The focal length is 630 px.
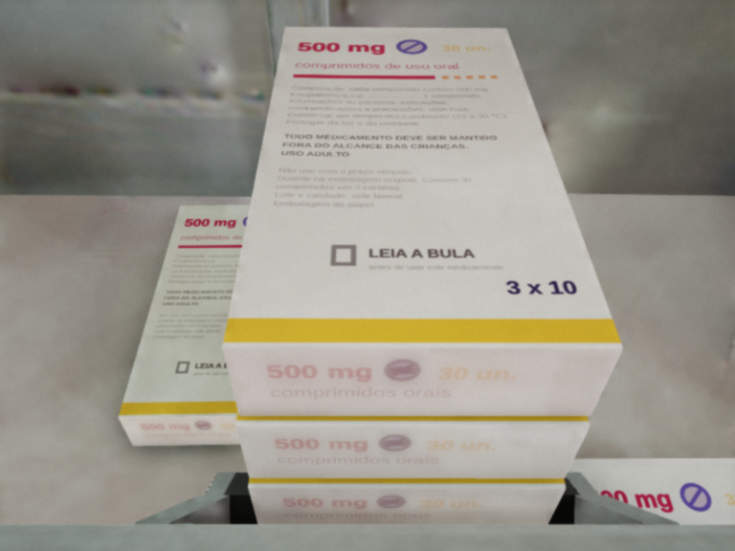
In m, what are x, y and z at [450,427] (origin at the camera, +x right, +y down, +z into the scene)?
(0.016, 0.030, 0.124)

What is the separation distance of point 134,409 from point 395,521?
0.445ft

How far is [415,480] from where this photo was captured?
0.139 meters

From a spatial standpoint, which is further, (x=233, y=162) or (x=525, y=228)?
(x=233, y=162)

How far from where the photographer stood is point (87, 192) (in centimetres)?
41.9

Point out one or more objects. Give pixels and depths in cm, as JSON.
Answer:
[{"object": "white medicine box", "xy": [405, 227], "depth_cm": 13.2}]

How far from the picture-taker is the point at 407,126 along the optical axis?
0.521 ft

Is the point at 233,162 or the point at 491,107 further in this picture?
the point at 233,162

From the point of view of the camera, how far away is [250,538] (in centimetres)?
11.7

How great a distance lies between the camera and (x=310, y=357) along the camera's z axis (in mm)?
111

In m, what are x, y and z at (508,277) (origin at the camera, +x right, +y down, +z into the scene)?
(0.027, 0.000, 0.121)

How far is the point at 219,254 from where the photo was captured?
1.001ft

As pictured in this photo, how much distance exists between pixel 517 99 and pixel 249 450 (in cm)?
11.2

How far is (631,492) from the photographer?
0.198m

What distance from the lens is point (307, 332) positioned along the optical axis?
0.365 ft

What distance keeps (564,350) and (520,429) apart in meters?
0.023

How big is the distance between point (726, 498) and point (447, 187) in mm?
141

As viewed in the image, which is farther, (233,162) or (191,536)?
(233,162)
